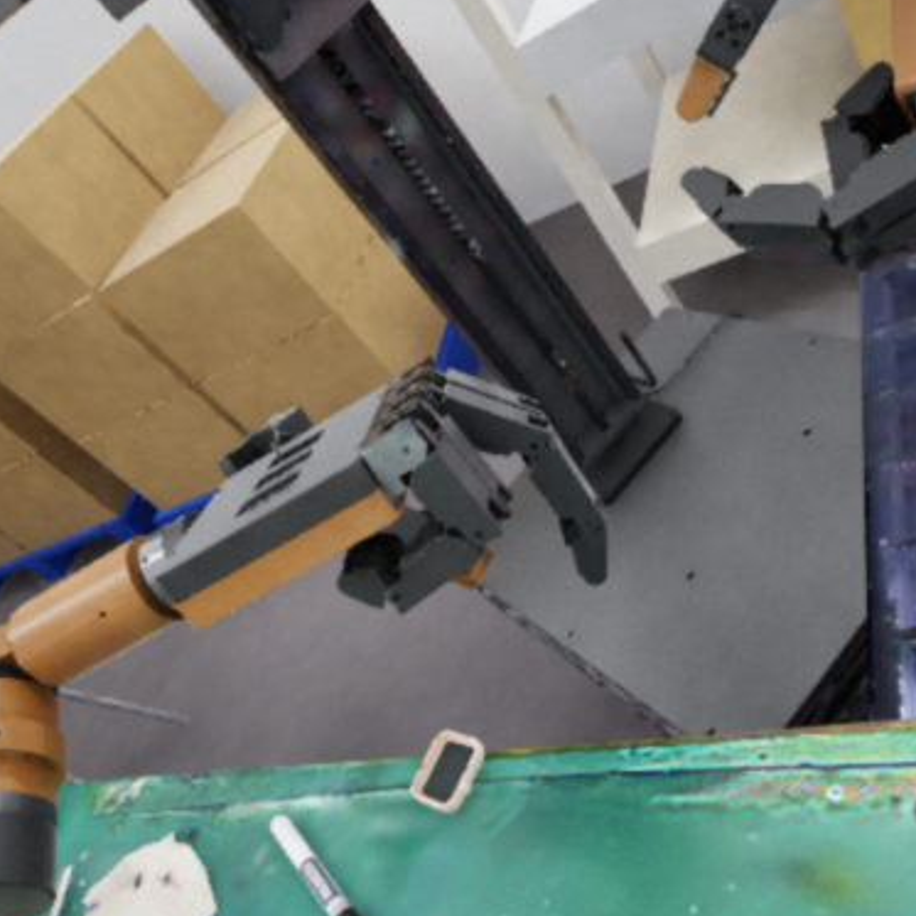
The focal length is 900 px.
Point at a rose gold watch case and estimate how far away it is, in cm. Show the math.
Location: (450, 777)
Opposite edges: (431, 807), (466, 737)
Apparent size = √((466 - 431)² + (807 - 737)²) = 78 px
Physical size ≈ 4.5 cm
Distance = focal length × physical size / apparent size = 900 × 4.5 / 78 = 51.9 cm
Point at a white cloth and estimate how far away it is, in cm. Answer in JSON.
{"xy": [165, 904], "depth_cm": 59.6}
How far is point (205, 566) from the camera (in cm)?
41.2
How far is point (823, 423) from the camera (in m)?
1.08
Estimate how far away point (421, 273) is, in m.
1.03
